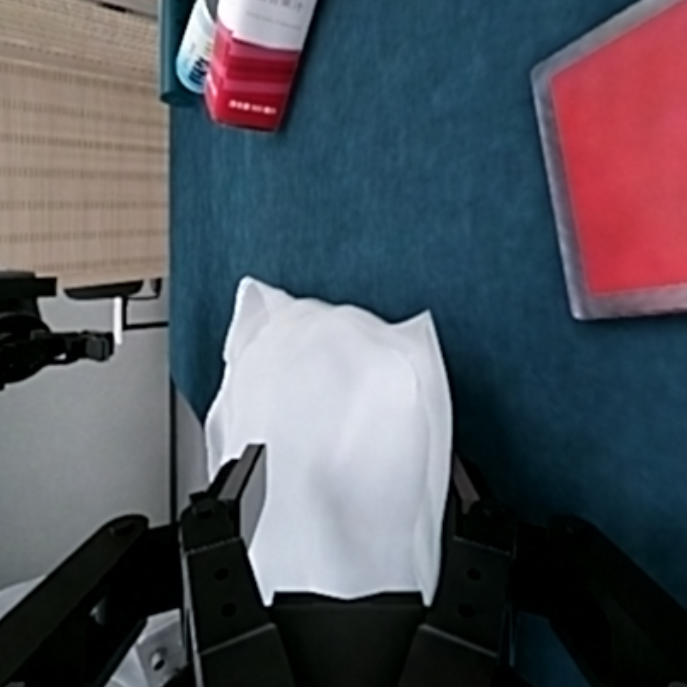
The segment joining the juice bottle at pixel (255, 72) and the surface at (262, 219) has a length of 13.9cm.
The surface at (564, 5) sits 11.0cm from the camera.
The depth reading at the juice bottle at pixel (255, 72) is 26.5cm.
